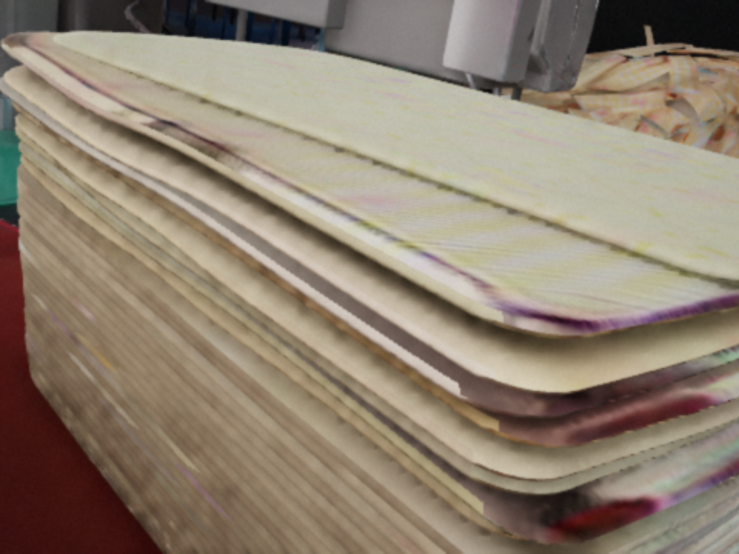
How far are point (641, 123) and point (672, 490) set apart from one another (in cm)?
104.3

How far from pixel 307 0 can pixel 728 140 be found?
630mm

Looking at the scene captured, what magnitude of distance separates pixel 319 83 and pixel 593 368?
0.618 feet

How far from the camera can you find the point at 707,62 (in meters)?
1.057

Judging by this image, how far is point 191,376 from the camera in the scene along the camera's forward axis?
0.200 metres

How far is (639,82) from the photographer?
1.087 metres

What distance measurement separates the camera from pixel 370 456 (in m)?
0.155

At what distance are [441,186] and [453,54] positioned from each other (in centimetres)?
42.2

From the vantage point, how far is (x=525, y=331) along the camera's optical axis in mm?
117

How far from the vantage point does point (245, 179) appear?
166 millimetres

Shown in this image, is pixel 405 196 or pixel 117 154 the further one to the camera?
pixel 117 154

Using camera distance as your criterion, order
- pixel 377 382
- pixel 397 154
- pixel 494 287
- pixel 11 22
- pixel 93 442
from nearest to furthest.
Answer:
pixel 494 287, pixel 377 382, pixel 397 154, pixel 93 442, pixel 11 22

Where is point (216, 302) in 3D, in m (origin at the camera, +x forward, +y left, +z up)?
(0.191, 0.037, -0.006)

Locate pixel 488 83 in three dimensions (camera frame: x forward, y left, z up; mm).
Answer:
(622, -93, 150)

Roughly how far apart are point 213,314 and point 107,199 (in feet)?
0.196

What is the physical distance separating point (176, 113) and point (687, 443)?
148mm

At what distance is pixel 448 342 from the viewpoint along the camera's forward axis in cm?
12.8

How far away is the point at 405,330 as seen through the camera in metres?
0.134

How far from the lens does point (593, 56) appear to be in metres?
1.218

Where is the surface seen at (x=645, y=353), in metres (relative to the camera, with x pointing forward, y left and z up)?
(0.138, -0.048, -0.013)

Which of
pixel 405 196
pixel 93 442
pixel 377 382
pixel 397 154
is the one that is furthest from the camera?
pixel 93 442

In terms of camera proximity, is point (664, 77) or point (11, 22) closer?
point (11, 22)

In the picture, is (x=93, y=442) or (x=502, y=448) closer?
(x=502, y=448)
